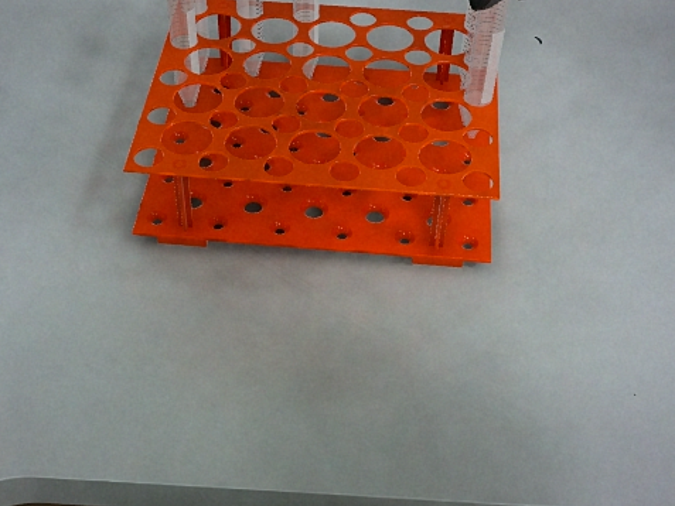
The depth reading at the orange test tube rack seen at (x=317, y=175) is 0.605m.
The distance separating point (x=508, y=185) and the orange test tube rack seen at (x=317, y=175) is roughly 0.143m.
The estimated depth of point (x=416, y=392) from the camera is 0.577m.
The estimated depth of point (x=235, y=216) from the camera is 0.650m.
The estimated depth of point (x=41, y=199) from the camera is 0.669m.
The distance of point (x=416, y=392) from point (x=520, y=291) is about 0.094m.
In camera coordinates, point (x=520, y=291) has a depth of 0.627m.
